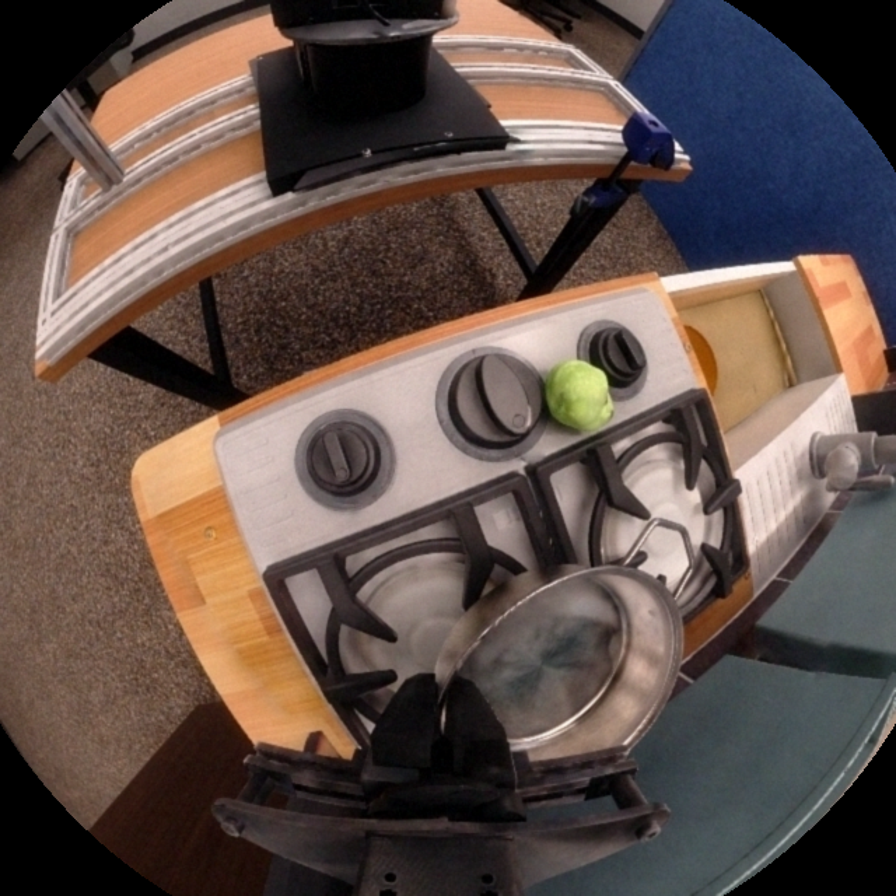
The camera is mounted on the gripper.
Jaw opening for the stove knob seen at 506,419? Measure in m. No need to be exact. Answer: 0.05
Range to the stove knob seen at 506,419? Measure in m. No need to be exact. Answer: 0.16
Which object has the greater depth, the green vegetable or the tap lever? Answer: tap lever
